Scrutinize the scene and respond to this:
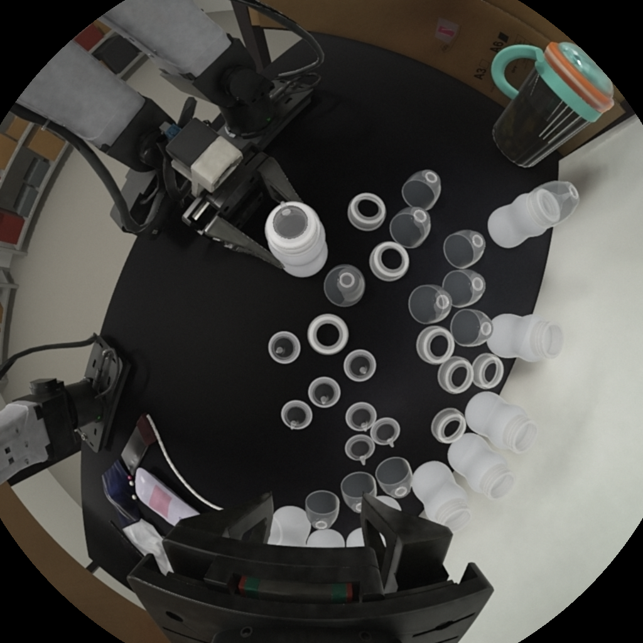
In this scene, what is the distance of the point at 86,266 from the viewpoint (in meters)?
1.07

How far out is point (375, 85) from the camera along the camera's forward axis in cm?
28.3

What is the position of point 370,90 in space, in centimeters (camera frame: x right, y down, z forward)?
(7.5, -35.6, 28.3)

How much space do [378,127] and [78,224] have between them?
187.5 cm

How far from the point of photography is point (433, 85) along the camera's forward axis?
0.917 feet

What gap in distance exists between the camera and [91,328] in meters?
1.07

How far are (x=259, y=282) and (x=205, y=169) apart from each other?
163 millimetres

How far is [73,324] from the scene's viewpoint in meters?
1.07

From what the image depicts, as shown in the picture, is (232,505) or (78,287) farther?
(78,287)

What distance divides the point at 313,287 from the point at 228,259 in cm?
10.7

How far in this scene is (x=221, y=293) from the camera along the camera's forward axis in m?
0.29

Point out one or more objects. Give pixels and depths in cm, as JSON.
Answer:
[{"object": "ring", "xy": [444, 419], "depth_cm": 26.7}, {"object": "clear dome cap", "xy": [320, 507], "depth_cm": 25.8}, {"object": "bottle", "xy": [466, 454], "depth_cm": 24.1}, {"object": "teat", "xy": [361, 443], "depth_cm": 27.5}]

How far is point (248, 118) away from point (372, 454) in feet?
1.41

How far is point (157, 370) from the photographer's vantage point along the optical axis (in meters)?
0.29

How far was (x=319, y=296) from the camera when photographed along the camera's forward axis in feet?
0.94

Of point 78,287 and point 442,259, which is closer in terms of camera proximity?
point 442,259

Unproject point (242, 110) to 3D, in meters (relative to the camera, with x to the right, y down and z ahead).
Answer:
(-0.089, -0.236, 0.214)

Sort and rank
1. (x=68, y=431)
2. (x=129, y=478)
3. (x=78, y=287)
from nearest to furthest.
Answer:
(x=68, y=431) → (x=129, y=478) → (x=78, y=287)
